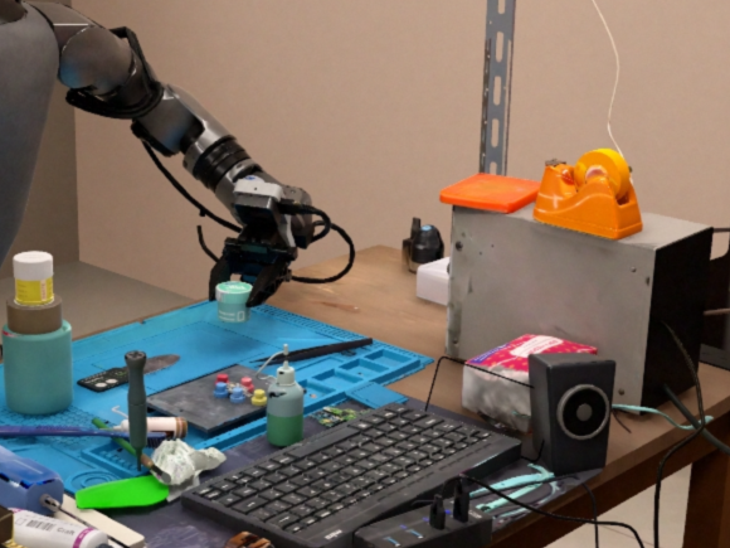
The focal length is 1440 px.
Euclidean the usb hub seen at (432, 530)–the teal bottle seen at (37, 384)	0.42 m
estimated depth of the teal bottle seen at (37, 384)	1.29 m
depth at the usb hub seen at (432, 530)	1.07 m
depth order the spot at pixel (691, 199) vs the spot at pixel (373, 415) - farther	the spot at pixel (691, 199)
